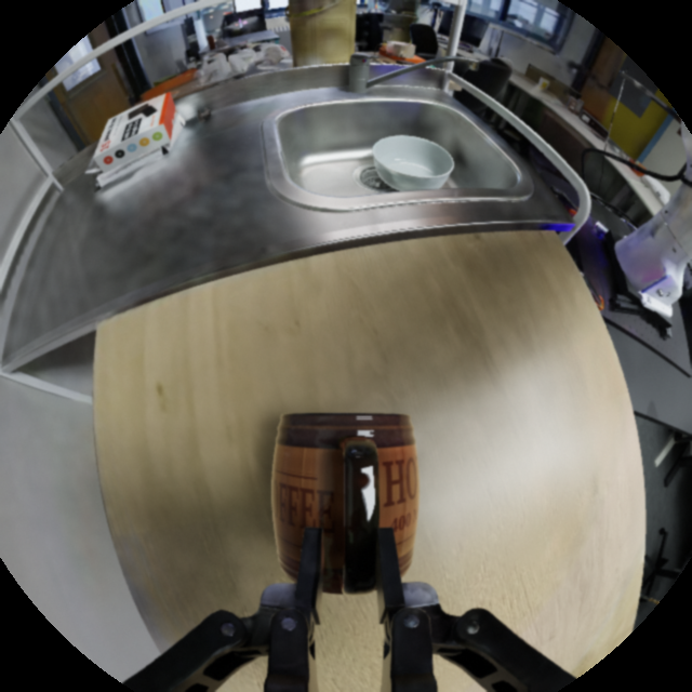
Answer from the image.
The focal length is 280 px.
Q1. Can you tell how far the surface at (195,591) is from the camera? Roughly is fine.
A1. 0.16 m

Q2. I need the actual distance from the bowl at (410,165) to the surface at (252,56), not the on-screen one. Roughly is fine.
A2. 0.90 m

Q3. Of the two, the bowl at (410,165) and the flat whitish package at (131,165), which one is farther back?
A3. the bowl

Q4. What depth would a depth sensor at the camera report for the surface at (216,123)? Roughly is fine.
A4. 0.42 m

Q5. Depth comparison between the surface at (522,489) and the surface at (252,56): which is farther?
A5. the surface at (252,56)

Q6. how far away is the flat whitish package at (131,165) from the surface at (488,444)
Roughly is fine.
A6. 0.74 m

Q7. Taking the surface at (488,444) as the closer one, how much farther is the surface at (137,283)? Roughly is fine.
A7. 0.06 m

